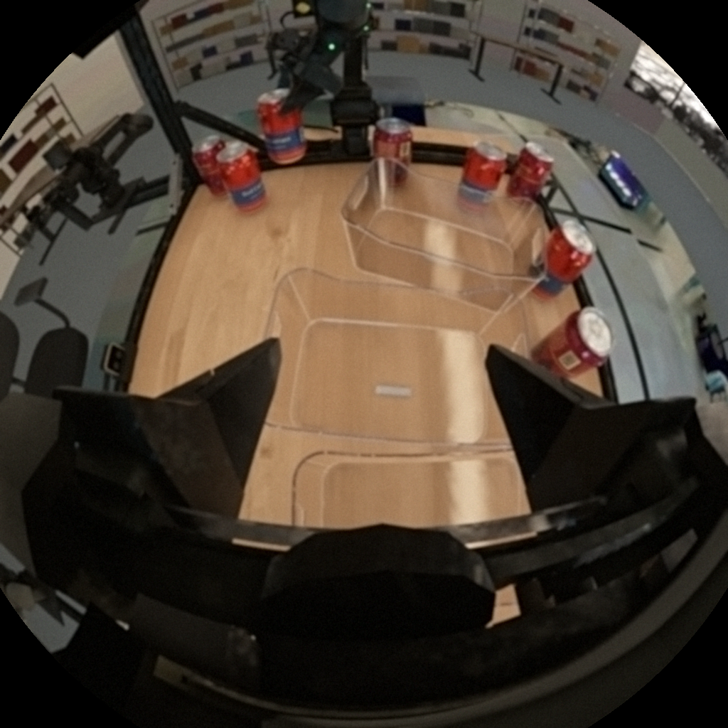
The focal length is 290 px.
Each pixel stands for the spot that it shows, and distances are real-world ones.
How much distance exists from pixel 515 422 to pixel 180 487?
98mm

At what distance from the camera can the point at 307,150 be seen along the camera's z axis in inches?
20.05

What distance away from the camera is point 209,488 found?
6.0cm

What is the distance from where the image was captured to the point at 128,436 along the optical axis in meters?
0.040

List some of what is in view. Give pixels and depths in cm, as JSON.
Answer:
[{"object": "dark red soda can", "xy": [525, 183], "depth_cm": 40.1}, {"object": "clear plastic bin", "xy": [456, 237], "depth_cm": 42.1}]

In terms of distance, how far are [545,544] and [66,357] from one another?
49.85 inches

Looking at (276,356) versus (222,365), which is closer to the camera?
(222,365)

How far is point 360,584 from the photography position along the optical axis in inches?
0.64

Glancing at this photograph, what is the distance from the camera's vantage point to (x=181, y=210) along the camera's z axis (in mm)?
454

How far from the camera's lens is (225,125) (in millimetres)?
379

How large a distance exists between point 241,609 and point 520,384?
0.095 m

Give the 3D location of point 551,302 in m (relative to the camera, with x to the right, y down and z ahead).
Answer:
(0.291, -0.095, 0.386)

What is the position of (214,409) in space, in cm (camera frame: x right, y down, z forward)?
(-3.6, 1.1, 6.3)

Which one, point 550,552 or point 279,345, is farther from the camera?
point 279,345

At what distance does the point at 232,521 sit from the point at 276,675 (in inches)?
1.52

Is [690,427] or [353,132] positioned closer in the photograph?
[690,427]

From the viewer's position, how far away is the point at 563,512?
48 millimetres

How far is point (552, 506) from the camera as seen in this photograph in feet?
0.221
